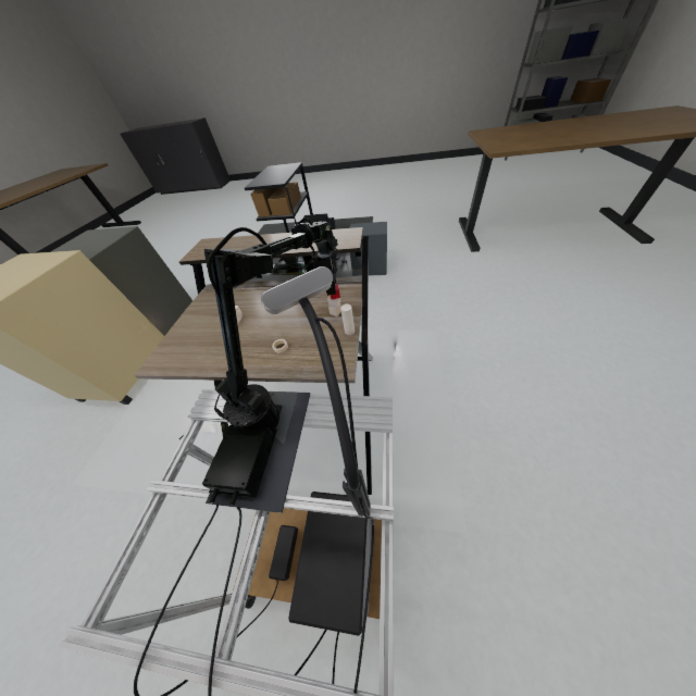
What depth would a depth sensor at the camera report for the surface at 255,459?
Close to 46.9 cm.

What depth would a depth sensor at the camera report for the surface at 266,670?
Close to 34.4 cm.

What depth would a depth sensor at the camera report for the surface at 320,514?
Close to 65.0 cm.

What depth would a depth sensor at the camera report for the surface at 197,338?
Close to 78.7 cm.

